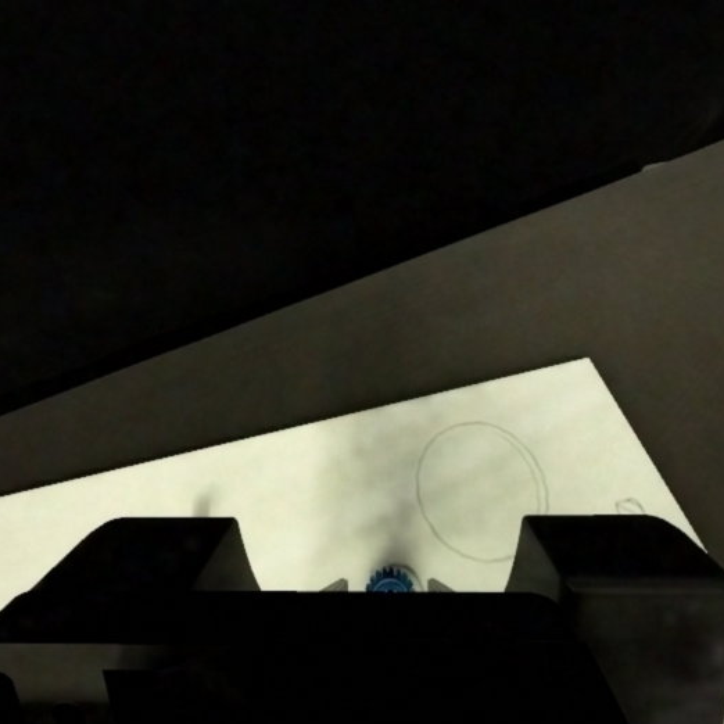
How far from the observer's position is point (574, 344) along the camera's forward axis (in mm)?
210

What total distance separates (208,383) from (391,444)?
12.0cm

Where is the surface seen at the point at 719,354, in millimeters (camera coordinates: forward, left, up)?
(201, -220, 7)

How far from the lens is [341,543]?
0.569 ft

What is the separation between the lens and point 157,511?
185 millimetres

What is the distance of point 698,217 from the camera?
0.244m

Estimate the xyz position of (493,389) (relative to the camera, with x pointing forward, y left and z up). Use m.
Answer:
(0.196, -0.076, -0.013)

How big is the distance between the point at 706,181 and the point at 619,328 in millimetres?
187

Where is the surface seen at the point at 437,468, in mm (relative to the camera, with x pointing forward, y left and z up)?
(183, -39, -52)

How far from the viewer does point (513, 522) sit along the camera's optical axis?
0.560ft

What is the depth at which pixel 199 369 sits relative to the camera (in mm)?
222

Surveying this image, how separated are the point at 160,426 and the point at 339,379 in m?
0.108

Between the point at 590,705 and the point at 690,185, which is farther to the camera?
the point at 690,185

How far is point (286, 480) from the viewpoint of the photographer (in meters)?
0.186

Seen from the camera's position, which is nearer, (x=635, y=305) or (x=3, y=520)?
(x=3, y=520)

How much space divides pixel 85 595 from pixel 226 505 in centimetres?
15.6

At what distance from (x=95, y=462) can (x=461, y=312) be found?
0.236 metres

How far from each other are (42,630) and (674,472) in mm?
242

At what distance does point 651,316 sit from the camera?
0.702ft

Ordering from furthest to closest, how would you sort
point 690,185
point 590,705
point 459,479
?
point 690,185, point 459,479, point 590,705

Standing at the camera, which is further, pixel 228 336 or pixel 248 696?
pixel 228 336

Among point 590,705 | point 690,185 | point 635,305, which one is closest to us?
point 590,705

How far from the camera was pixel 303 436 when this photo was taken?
19.4cm
